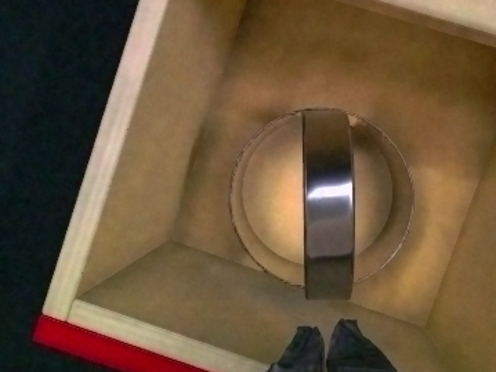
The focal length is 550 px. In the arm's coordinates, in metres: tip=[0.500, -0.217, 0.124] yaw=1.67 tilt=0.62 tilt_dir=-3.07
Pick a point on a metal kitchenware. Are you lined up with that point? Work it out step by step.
Metal kitchenware: pixel (321, 198)
Where the gripper would land, going straight down: (319, 298)
Gap right in the picture ≈ 0.000 m
Gap up in the picture ≈ 0.028 m
Picture right, in the arm's axes = (cos(yaw), sin(yaw)) = (cos(1.67), sin(1.67)) = (-0.099, 0.995)
Picture up, in the arm's axes = (-sin(yaw), cos(yaw)) = (-0.995, -0.099)
Move = gap right · picture right + gap up · picture up = 0.000 · (-0.099, 0.995) + 0.028 · (-0.995, -0.099) = (-0.028, -0.003) m
Target = tip + move = (0.500, -0.217) + (-0.028, -0.003) = (0.472, -0.220) m
Length of the move = √((-0.028)² + (-0.003)²) = 0.028 m
Lined up (within 0.02 m)? 0.028 ≥ 0.02, so no
